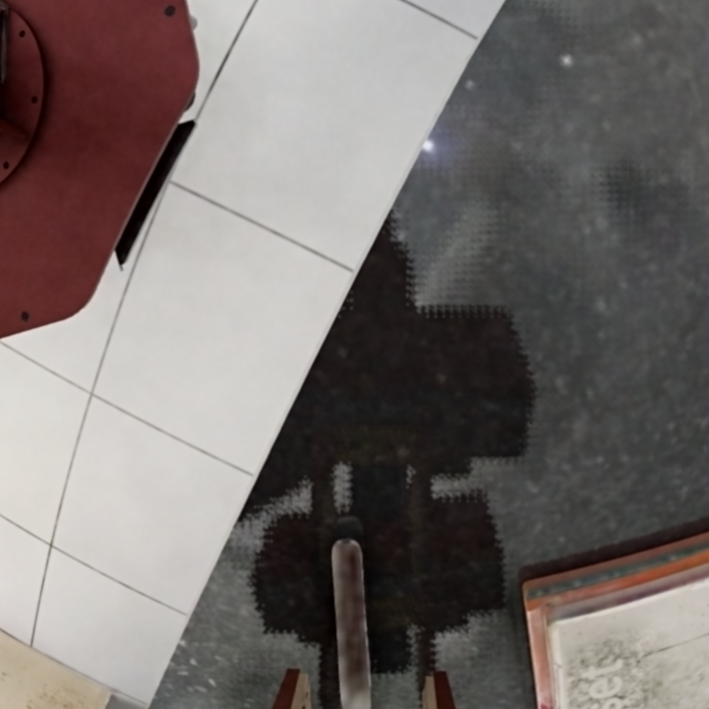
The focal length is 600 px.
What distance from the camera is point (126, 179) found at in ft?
2.075

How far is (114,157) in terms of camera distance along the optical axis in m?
0.625

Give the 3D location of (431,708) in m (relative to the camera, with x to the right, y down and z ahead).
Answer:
(0.017, 0.085, 0.126)

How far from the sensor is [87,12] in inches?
22.45

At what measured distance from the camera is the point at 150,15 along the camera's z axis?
571 mm

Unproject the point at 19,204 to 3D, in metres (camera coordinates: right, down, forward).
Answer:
(-0.413, -0.181, 0.647)

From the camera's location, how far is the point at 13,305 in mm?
689

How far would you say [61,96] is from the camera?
1.980 ft

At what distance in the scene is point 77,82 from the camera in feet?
1.961

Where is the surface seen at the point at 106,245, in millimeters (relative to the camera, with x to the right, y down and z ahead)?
(-291, -126, 658)

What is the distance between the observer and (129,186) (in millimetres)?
635

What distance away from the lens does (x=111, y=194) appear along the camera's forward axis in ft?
2.095
